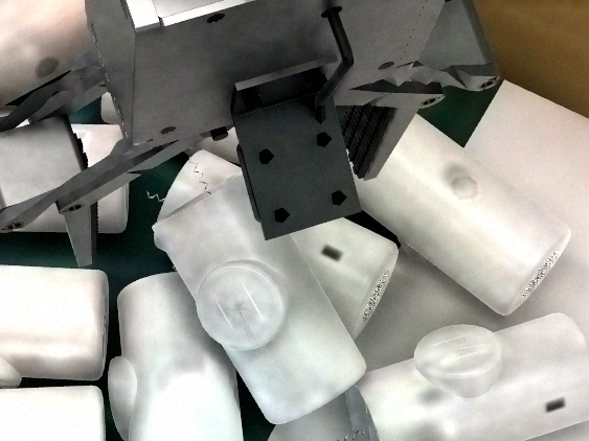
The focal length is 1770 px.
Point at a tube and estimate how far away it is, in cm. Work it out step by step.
Pixel: (290, 323)
Edge pixels: (197, 196), (320, 406)
Apparent size = sqrt((320 - 197)^2 + (406 - 196)^2) = 243 px
Physical size: about 9.3 cm
Depth = focal length * physical size / apparent size = 1770 * 9.3 / 243 = 67.7 cm
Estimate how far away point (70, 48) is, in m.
0.76
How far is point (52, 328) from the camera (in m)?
0.70
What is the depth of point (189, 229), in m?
0.67
